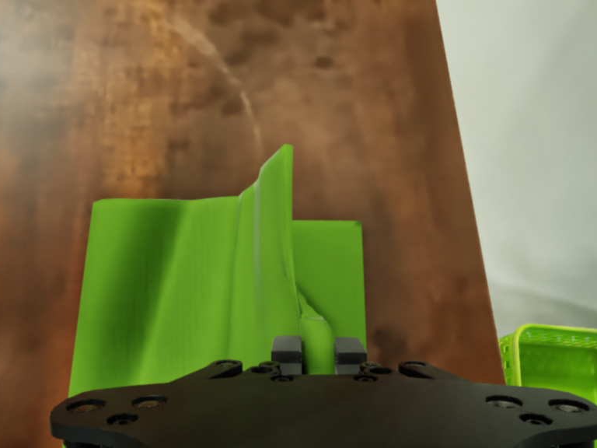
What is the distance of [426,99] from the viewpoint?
0.307 metres

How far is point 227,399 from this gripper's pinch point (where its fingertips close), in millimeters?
67

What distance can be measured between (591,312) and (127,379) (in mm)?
710

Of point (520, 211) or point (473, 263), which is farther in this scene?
point (520, 211)

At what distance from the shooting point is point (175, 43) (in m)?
0.281

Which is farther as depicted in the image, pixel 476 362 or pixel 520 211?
pixel 520 211

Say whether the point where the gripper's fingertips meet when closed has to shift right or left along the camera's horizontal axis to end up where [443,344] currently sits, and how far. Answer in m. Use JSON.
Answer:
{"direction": "right", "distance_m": 0.064}

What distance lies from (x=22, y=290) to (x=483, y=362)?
0.211 metres

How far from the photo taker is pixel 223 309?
0.224 meters

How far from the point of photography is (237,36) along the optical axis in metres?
0.291

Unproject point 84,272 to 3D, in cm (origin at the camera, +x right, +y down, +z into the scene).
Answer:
(-9.0, 2.0, 23.2)

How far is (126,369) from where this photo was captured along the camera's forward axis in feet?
0.728

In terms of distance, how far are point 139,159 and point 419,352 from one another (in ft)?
0.524

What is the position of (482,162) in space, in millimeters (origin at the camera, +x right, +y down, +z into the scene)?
(334, -112, 995)

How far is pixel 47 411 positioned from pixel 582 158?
2.468 feet

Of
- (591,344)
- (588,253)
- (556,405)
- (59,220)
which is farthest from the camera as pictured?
(588,253)

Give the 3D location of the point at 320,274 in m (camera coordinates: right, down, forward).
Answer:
(0.010, 0.024, 0.256)

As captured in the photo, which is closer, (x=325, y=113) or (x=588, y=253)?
(x=325, y=113)

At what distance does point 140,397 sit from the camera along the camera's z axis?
0.096m

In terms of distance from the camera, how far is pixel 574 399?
94mm

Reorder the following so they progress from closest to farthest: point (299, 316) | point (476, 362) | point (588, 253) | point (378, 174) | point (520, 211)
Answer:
point (299, 316)
point (476, 362)
point (378, 174)
point (588, 253)
point (520, 211)

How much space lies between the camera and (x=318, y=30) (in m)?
0.305

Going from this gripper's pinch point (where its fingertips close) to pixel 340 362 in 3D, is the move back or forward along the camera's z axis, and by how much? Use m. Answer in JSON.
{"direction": "back", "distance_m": 0.019}

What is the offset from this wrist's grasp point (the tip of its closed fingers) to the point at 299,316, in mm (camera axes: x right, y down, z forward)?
(-5, -14, 5)

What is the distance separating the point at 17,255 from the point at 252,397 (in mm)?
175

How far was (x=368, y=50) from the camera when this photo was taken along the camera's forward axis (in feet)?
1.012

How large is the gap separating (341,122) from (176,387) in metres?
0.211
